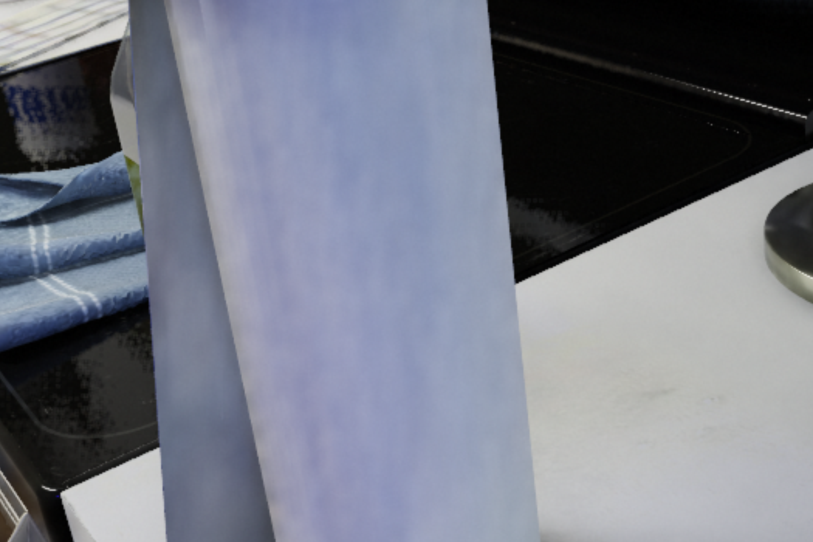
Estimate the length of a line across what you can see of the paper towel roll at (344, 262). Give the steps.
Physical span ~ 12.8 cm
Endpoints: (147, 277), (510, 251)
Span in the image = sqrt((510 - 147)**2 + (277 - 251)**2) = 364 px
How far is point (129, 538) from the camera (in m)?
0.56
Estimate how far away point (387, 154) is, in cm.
36.9
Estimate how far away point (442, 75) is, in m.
0.37
